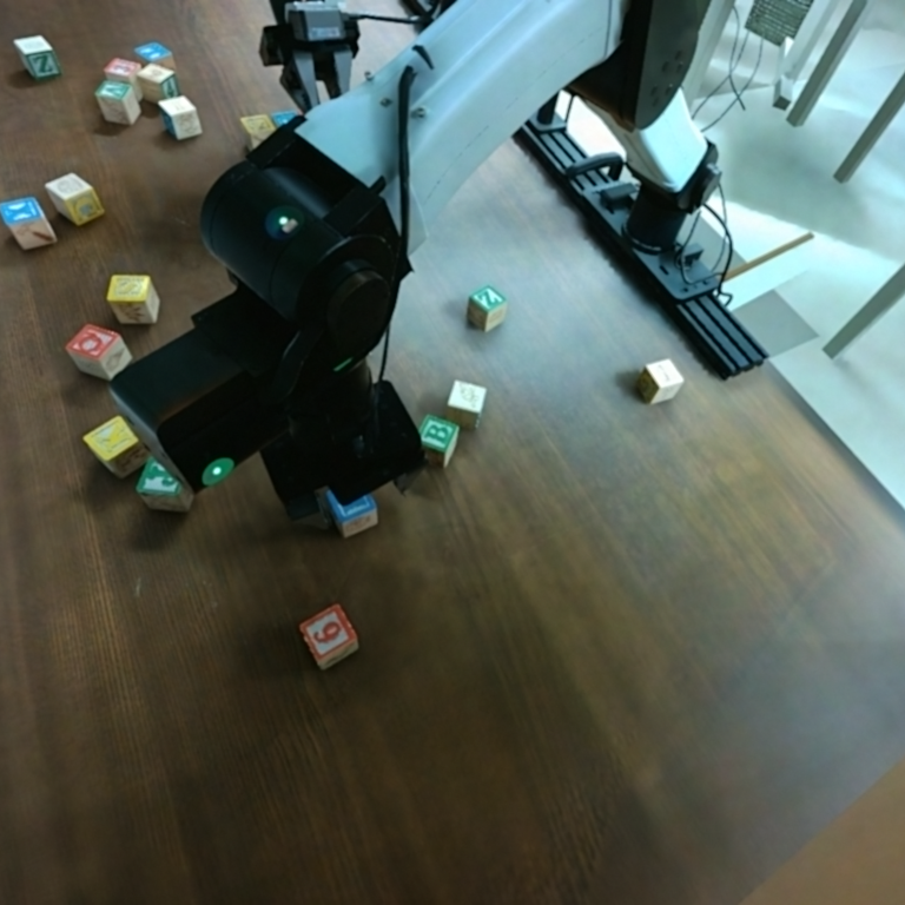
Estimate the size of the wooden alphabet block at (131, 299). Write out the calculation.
True size ≈ 4.4 cm
Edges: (108, 299), (158, 299)
Size in pixels = 158 - 108 = 50 px
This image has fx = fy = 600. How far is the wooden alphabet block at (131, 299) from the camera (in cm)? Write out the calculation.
Depth = focal length × true size / size in pixels = 600 × 4.4 / 50 = 52.8 cm
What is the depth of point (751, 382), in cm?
66.4
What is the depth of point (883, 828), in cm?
39.7
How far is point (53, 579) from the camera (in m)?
0.436
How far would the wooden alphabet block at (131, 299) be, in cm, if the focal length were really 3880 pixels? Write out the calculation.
Depth = focal length × true size / size in pixels = 3880 × 4.4 / 50 = 341.4 cm
